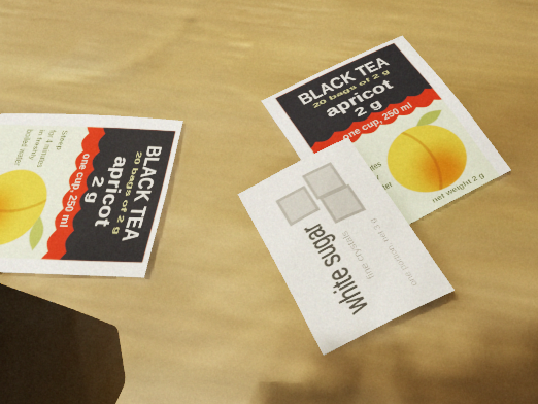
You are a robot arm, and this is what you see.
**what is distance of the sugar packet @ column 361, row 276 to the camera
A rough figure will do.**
Close to 6 inches.

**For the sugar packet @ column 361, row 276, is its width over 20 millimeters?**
yes

